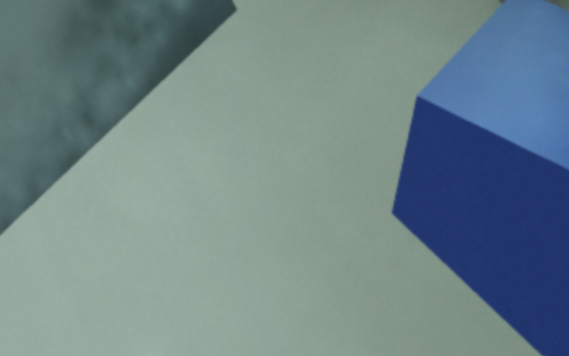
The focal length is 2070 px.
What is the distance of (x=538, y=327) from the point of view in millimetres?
682

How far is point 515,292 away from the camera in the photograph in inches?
26.67

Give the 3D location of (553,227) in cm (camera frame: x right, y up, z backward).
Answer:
(8.4, -1.5, -64.3)

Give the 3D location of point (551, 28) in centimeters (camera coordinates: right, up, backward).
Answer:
(8.6, 4.8, -66.2)

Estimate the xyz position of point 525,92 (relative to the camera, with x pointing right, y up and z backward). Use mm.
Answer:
(75, 27, -643)

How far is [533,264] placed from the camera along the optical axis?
0.66 m

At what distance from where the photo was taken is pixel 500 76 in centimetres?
64.8

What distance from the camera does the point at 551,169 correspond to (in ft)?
2.05

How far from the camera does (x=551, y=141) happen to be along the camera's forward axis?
0.63 meters

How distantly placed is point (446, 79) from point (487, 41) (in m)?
0.02

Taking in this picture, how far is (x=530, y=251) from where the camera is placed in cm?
65.8

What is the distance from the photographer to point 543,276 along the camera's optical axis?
66.2 cm

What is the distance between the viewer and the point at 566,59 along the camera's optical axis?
652 mm
